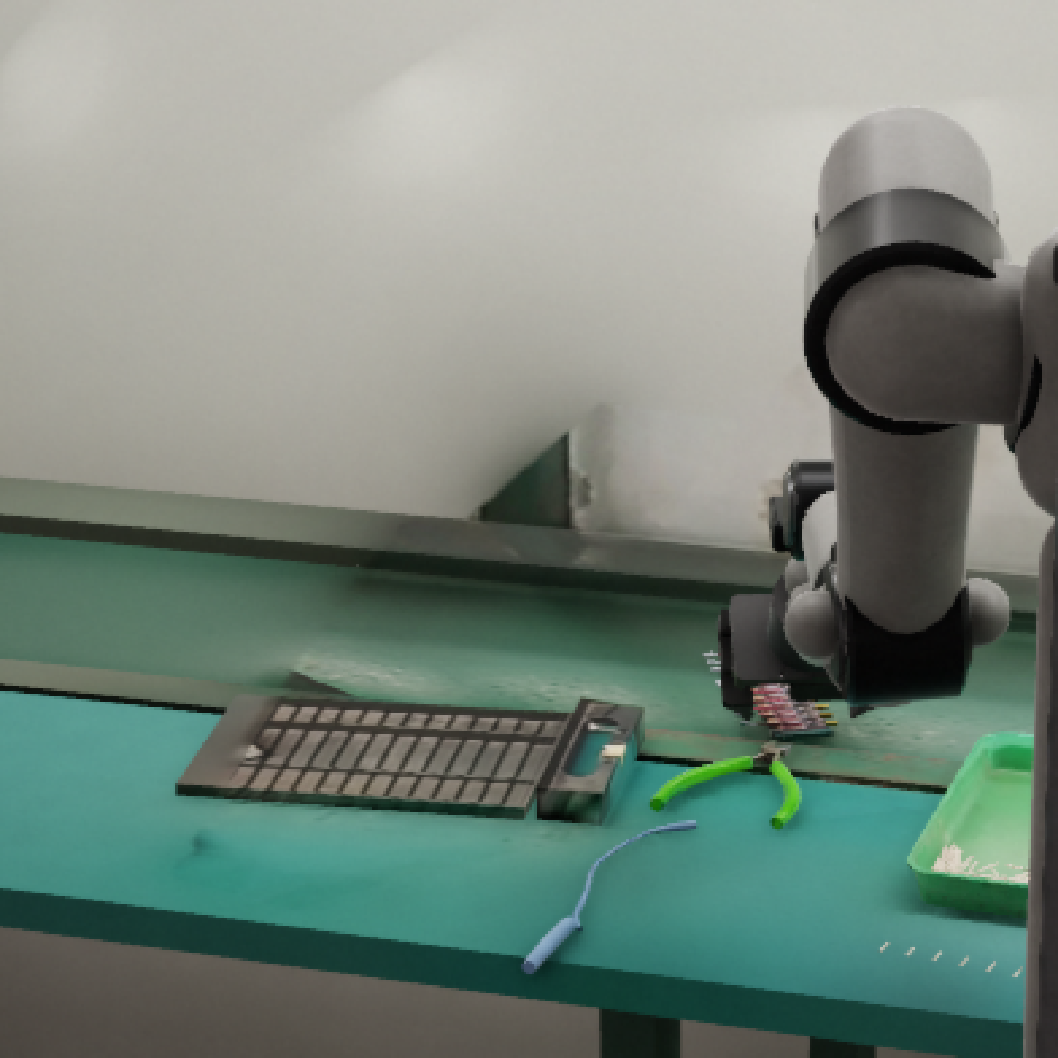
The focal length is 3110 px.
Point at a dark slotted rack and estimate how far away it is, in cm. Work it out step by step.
Location: (338, 762)
Opposite edges: (208, 736), (631, 763)
Size in the image = sqrt((631 - 208)**2 + (763 - 736)**2) = 424 px
True size ~ 28.5 cm
Depth = focal length * true size / size in the image = 3110 * 28.5 / 424 = 209.0 cm
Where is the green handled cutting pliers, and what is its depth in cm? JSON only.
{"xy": [743, 762], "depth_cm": 199.4}
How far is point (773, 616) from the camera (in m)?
2.002
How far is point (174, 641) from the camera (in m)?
2.264
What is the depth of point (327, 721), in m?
2.046
